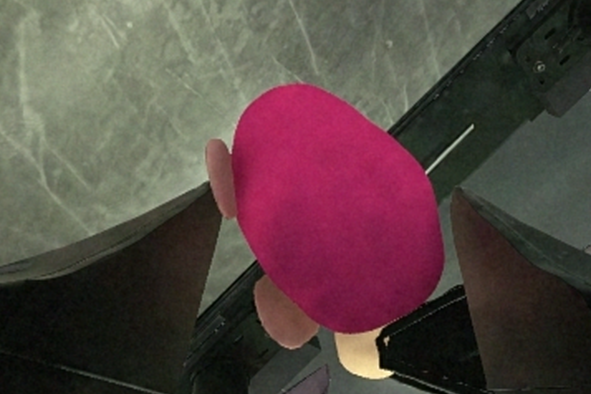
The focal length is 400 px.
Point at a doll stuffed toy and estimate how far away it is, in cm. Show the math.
Pixel: (340, 209)
Edge pixels: (257, 259), (433, 193)
Apparent span = sqrt((433 - 257)**2 + (259 - 193)**2) = 188 px
Real span ~ 6.0 cm
Distance = focal length * real span / apparent span = 400 * 6.0 / 188 = 12.8 cm
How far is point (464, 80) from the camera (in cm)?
47.1
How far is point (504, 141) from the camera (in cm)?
52.1
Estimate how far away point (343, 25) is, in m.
0.409
